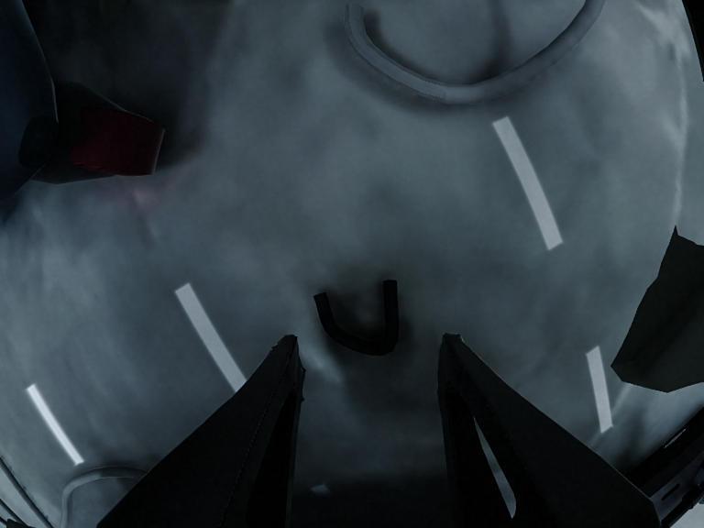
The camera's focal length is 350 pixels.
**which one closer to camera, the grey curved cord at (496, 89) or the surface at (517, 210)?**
The grey curved cord at (496, 89).

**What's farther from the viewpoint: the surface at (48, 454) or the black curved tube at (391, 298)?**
The surface at (48, 454).

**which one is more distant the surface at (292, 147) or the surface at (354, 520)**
The surface at (354, 520).

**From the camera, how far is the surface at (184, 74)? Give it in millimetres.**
Around 109 mm.

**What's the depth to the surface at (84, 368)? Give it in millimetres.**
Around 128 mm.

